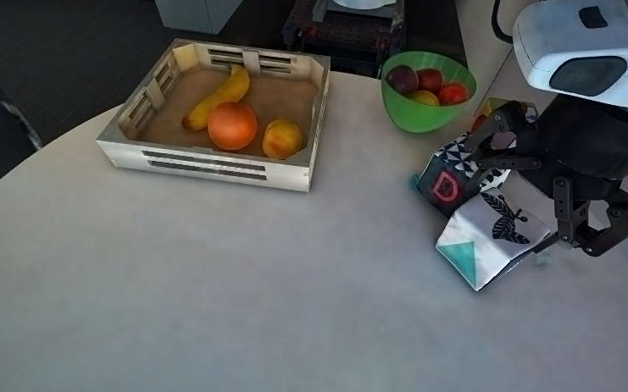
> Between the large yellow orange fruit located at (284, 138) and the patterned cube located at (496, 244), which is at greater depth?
large yellow orange fruit
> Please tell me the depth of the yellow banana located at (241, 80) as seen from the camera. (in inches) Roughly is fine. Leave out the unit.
22
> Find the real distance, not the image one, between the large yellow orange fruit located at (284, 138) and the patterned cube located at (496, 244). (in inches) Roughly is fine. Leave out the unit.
12
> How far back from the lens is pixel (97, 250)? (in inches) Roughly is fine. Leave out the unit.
15
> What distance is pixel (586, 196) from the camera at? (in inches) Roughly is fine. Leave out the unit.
9
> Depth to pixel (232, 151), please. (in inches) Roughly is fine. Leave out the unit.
19
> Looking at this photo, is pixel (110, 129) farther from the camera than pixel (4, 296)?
Yes
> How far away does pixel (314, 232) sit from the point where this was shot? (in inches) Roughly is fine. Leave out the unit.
16
